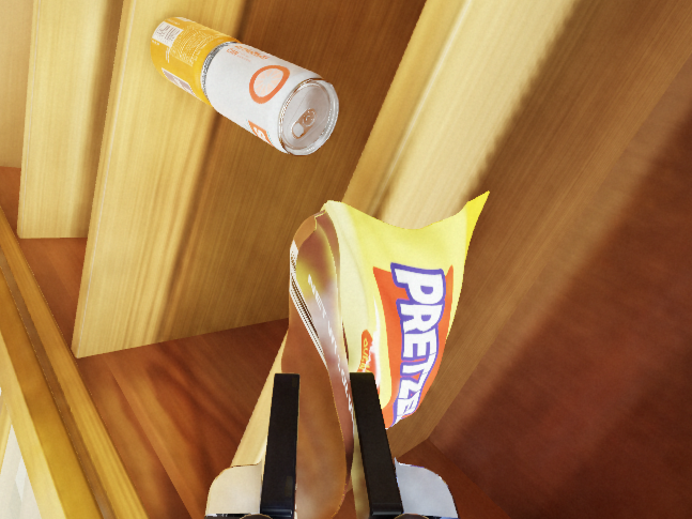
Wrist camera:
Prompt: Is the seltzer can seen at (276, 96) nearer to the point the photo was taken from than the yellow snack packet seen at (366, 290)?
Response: no

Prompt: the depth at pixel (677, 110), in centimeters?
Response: Around 48.7 centimeters.

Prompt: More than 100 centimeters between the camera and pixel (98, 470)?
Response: no

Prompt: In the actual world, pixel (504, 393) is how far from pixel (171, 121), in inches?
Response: ~20.9 inches

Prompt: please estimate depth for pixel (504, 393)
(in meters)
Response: It's 0.603 meters away.

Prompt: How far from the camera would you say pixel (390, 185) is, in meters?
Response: Its depth is about 0.227 meters.

